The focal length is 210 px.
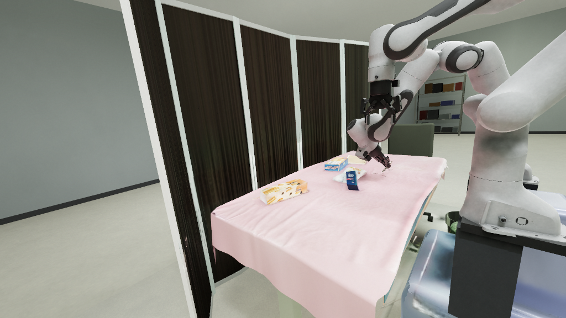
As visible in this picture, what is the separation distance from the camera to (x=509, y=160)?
557mm

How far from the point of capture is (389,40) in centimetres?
62.0

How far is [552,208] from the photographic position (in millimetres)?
550

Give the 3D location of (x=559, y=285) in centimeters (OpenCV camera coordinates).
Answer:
(87.6, 40.1, 65.8)

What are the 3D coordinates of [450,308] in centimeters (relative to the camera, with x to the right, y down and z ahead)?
(57.9, 51.6, 71.5)

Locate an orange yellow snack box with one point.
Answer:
(289, 190)

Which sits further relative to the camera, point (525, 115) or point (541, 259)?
point (541, 259)

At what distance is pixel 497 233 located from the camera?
1.883ft

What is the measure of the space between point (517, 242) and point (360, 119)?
698mm

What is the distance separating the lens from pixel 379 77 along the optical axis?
29.00 inches

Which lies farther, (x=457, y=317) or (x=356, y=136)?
(x=356, y=136)

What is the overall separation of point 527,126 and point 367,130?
51.4cm

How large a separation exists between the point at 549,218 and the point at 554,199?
1.016ft

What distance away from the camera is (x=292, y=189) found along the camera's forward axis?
0.991m

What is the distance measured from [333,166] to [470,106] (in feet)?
2.395

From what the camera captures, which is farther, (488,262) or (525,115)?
(488,262)

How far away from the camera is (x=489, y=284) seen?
2.055 feet

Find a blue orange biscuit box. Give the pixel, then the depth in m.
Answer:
(336, 163), 1.353 m

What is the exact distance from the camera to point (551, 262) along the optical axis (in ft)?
2.157
